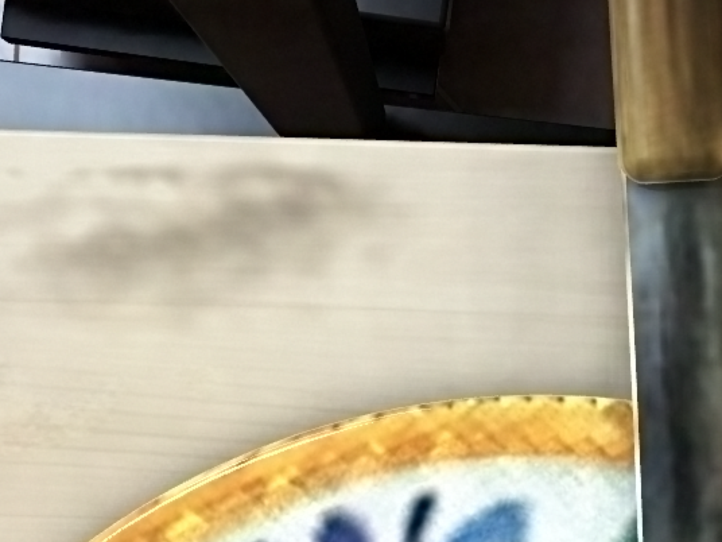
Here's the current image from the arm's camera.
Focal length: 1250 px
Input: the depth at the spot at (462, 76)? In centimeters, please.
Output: 117 centimeters.
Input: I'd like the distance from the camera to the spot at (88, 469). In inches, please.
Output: Around 10 inches.
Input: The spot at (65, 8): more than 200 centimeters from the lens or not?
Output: No
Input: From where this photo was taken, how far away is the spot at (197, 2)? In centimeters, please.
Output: Depth: 58 centimeters.
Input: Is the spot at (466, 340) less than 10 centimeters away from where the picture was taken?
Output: No
